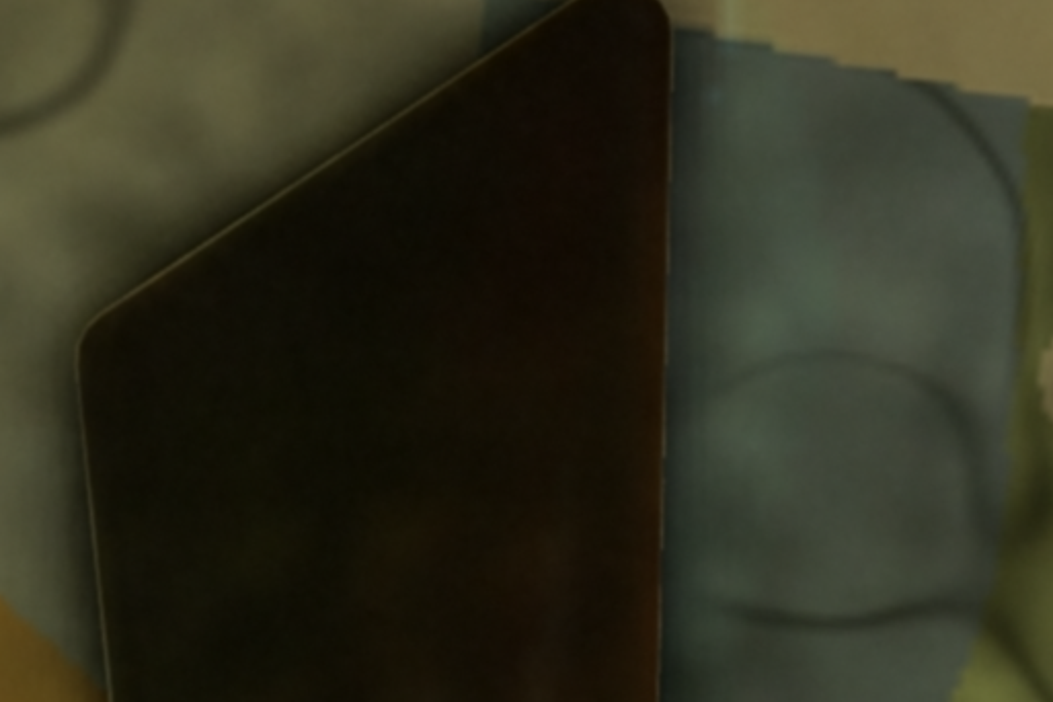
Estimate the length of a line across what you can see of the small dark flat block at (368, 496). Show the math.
Actual size ≈ 5.1 cm
Endpoints: (88, 490), (662, 503)
Size in pixels = sqrt((662 - 88)^2 + (503 - 490)^2) = 574 px
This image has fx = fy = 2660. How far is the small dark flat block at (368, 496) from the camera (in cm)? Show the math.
Distance from the camera = focal length * actual size / size in pixels = 2660 * 5.1 / 574 = 23.6 cm
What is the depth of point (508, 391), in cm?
23.4
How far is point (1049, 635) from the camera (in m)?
0.25
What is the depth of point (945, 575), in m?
0.25
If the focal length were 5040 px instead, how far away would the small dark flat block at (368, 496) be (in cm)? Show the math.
Distance from the camera = focal length * actual size / size in pixels = 5040 * 5.1 / 574 = 44.8 cm
